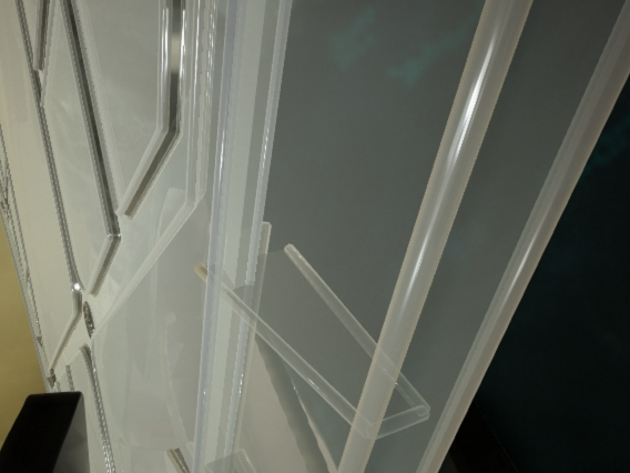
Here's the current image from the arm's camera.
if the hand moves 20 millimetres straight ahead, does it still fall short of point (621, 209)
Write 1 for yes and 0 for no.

0

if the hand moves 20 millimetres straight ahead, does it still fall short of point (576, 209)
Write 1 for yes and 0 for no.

0

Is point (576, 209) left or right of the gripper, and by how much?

4.5 centimetres right

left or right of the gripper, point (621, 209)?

right

